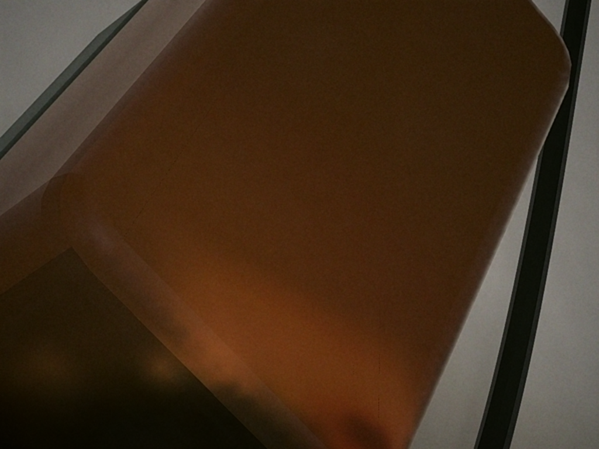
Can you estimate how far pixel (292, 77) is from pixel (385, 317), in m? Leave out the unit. 0.055
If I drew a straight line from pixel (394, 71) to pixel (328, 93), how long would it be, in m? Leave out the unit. 0.029
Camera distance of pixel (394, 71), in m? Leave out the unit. 0.396
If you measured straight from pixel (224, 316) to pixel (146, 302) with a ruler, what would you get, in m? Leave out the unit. 0.017
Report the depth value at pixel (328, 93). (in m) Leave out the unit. 0.372
